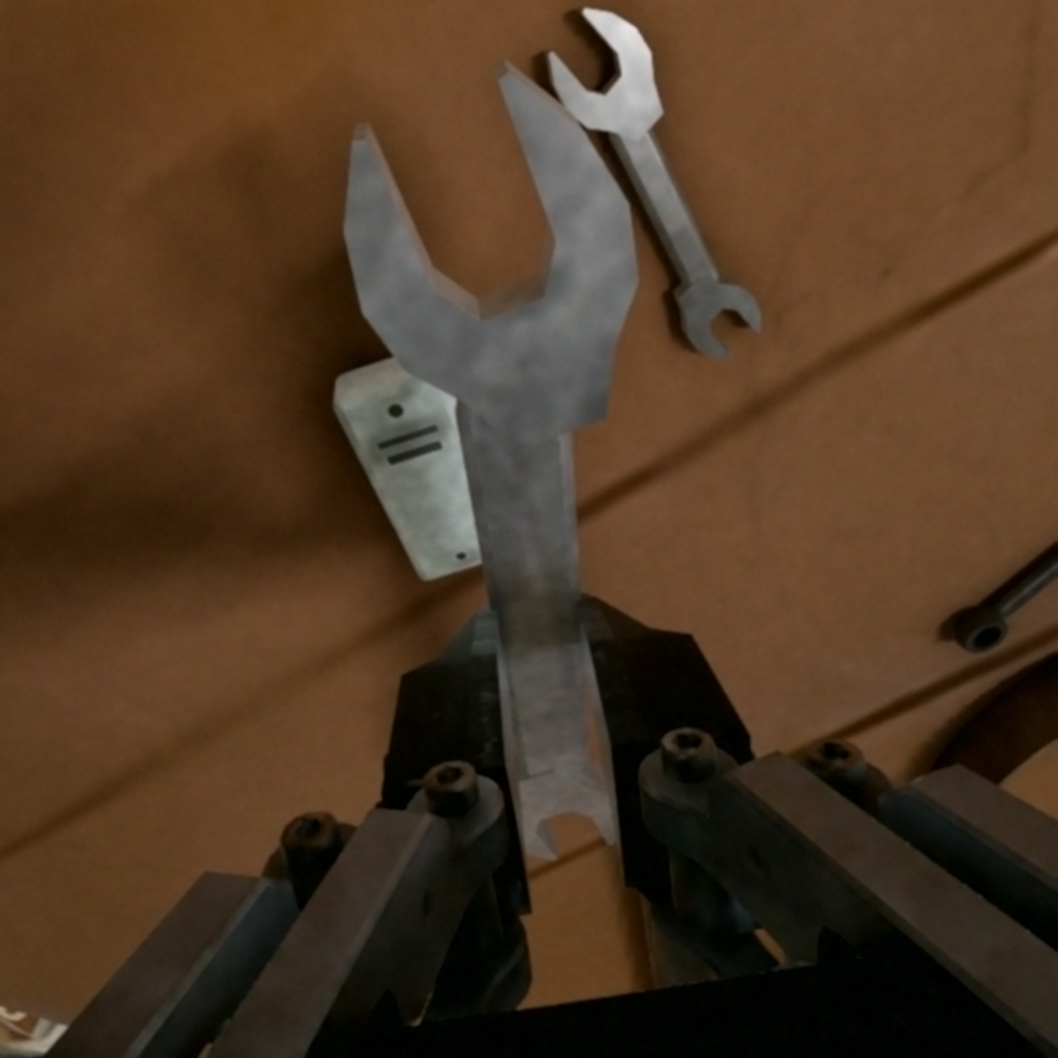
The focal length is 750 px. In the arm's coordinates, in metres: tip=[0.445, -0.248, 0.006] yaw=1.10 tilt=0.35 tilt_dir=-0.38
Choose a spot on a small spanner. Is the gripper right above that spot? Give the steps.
Small spanner: at (635, 103)
Spot straight below the gripper: (511, 497)
Error right in the image ≈ 0.028 m
Error up in the image ≈ 0.077 m
Image right, in the arm's axes = (cos(yaw), sin(yaw)) = (cos(1.10), sin(1.10)) = (0.454, 0.891)
Image up, in the arm's axes = (-sin(yaw), cos(yaw)) = (-0.891, 0.454)
Move = error right × image right + error up × image up = 0.028 × (0.454, 0.891) + 0.077 × (-0.891, 0.454) = (-0.056, 0.060) m
Target = tip + move = (0.445, -0.248) + (-0.056, 0.060) = (0.389, -0.188) m
Distance to move = √((-0.056)² + 0.060²) = 0.082 m
Lined up (within 0.02 m)? 0.082 ≥ 0.02, so no
